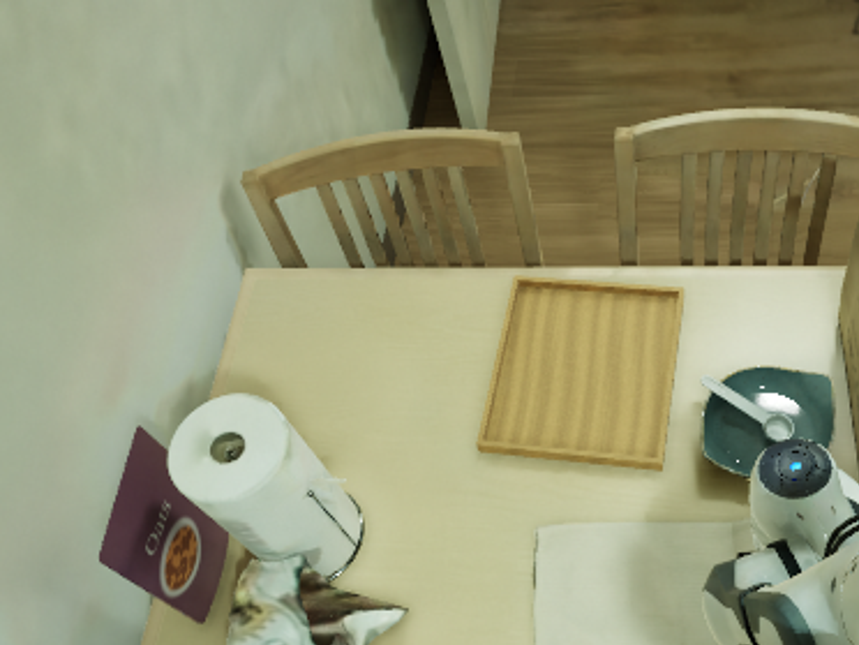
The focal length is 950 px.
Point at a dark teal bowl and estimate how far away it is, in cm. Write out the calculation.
Location: (756, 382)
Edges: (722, 379), (835, 414)
Size in the image = sqrt((835 - 722)^2 + (414 - 379)^2) = 118 px
Actual size: about 16.5 cm
Depth = focal length * actual size / size in the image = 950 * 16.5 / 118 = 132.8 cm
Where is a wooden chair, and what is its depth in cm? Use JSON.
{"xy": [396, 144], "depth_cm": 157.1}
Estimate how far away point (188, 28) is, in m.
1.509
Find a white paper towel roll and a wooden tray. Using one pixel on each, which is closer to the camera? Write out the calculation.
White paper towel roll: pixel (280, 484), depth: about 110.7 cm
Wooden tray: pixel (610, 377), depth: about 142.2 cm
Comparison: 110.7 < 142.2
Closer: white paper towel roll
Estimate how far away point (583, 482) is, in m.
1.357
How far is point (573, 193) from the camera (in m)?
2.606
